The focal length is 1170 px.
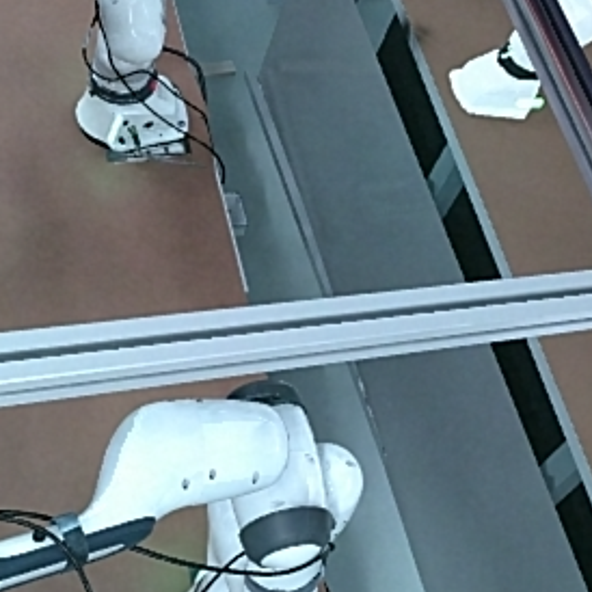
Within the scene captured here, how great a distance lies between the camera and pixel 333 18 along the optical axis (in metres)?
3.039

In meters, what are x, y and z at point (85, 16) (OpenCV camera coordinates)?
(-0.468, -0.623, 2.598)

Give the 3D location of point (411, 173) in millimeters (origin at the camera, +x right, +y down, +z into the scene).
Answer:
(271, -286, 2717)

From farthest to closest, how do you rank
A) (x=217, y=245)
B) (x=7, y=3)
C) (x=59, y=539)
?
(x=7, y=3)
(x=217, y=245)
(x=59, y=539)

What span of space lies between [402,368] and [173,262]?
0.788 meters

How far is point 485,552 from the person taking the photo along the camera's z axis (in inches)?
102.33

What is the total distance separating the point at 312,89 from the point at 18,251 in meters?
1.230

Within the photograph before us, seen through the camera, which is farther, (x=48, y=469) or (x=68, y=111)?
(x=68, y=111)

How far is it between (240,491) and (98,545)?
165 millimetres

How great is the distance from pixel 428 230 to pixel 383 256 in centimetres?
26.8

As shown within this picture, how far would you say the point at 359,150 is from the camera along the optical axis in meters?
2.979

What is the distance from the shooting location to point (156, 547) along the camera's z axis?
6.680ft

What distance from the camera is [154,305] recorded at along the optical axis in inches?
89.30

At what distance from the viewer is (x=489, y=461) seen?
2531 millimetres

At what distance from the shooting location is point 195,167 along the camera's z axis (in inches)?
96.51

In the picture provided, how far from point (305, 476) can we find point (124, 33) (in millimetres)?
1033

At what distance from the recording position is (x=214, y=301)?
7.566 feet

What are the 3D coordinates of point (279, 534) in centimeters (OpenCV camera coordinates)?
(-1.5, 25.7, 131.8)

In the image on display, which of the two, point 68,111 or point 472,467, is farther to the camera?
point 472,467

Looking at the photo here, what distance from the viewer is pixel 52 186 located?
7.703 ft

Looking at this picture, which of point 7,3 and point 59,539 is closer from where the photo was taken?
point 59,539

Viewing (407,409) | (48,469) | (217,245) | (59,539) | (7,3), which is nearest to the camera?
(59,539)

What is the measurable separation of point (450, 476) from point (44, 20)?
136.6cm
